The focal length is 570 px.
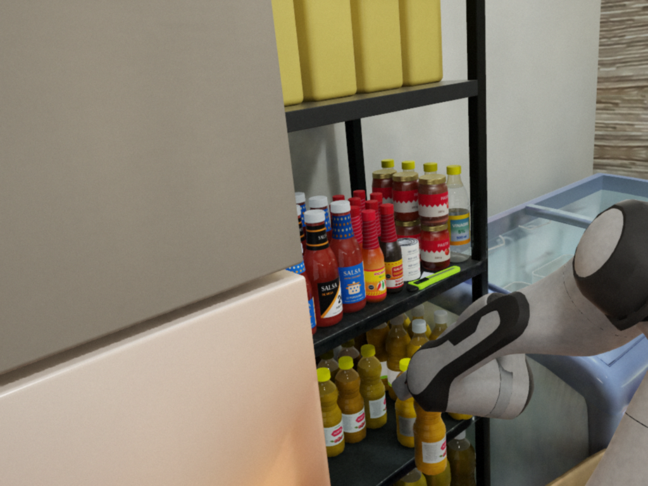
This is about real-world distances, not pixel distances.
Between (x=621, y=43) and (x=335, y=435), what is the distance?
1997mm

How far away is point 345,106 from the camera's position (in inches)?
35.30

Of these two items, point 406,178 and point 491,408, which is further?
point 406,178

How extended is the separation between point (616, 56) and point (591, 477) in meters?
2.296

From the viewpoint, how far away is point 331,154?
1.488 meters

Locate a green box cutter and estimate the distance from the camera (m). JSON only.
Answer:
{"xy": [431, 279], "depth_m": 1.132}

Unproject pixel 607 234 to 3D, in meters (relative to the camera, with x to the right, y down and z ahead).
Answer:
(0.239, -0.007, 0.478)

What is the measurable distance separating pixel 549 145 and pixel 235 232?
202.7cm

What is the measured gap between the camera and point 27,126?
1.156 ft

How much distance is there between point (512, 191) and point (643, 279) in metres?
1.723

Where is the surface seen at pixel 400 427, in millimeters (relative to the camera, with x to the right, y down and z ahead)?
(164, 396, 1215)

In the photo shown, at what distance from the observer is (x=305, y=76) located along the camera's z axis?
949 millimetres

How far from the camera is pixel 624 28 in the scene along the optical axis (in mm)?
2251

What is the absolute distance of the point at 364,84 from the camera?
1.021 meters

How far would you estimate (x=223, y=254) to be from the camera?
0.460 metres

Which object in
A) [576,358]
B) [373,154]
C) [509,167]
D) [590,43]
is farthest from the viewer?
[590,43]

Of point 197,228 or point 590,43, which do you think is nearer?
point 197,228

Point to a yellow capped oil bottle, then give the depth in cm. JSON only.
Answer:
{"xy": [422, 428], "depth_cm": 106.9}

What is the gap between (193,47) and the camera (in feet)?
1.356
